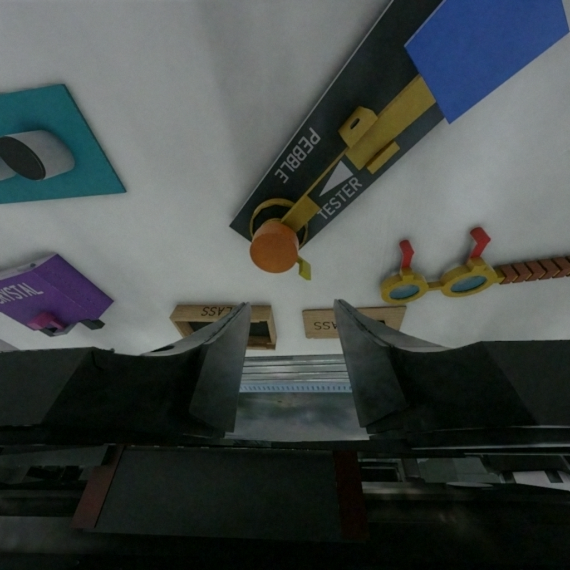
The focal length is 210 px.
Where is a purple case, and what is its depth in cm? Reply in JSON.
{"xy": [54, 286], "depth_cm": 25.7}
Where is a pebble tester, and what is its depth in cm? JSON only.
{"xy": [397, 77], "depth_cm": 13.0}
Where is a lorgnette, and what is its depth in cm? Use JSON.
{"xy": [553, 265], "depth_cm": 20.8}
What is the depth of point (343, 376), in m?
0.420
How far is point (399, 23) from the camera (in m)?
0.116
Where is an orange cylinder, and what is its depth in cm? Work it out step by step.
Position in the image: (269, 245)
Edges: (273, 223), (273, 273)
Apparent size = 273 − 223 = 50 px
Physical size ≈ 3.8 cm
Distance from the camera = focal length × physical size ÷ apparent size = 210 × 3.8 ÷ 50 = 16.0 cm
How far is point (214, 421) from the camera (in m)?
0.085
